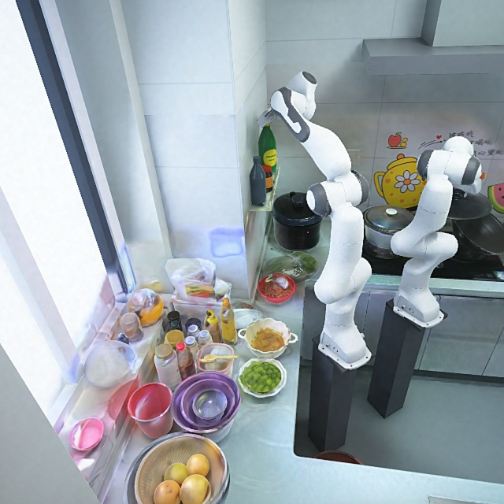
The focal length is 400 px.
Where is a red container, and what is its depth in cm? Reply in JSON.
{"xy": [149, 407], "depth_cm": 143.2}
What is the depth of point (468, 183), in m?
1.433
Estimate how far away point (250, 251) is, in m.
1.820
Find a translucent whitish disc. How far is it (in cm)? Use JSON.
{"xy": [102, 364], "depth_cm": 140.1}
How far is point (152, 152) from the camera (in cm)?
149.4
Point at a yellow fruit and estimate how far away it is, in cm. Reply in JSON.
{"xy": [189, 489], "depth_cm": 109.0}
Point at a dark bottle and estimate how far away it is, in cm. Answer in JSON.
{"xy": [256, 196], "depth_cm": 168.6}
